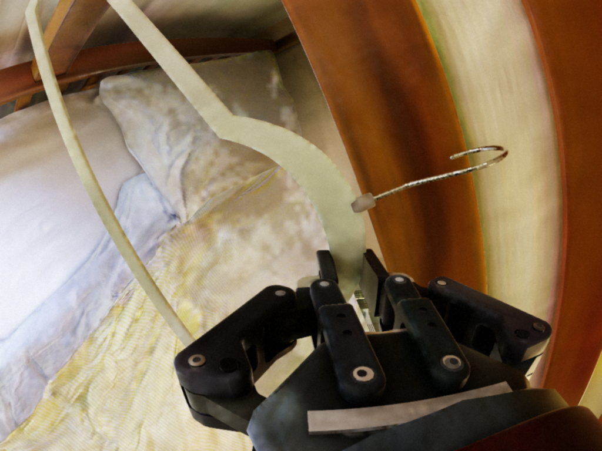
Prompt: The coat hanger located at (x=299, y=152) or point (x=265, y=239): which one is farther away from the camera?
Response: Point (x=265, y=239).

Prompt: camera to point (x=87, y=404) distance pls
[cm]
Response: 44.8 centimetres.

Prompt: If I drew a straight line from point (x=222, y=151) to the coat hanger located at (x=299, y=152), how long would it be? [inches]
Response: 26.3 inches.

